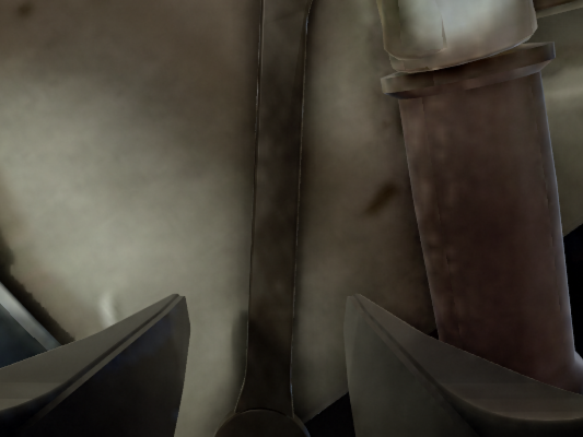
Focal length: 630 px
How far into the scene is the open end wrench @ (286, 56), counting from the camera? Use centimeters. 15.1cm
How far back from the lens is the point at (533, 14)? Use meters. 0.115m
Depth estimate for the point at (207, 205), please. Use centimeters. 15.9cm
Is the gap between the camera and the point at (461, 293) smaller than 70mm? Nope
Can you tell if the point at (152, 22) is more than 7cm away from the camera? Yep
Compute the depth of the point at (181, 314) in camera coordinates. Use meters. 0.119m
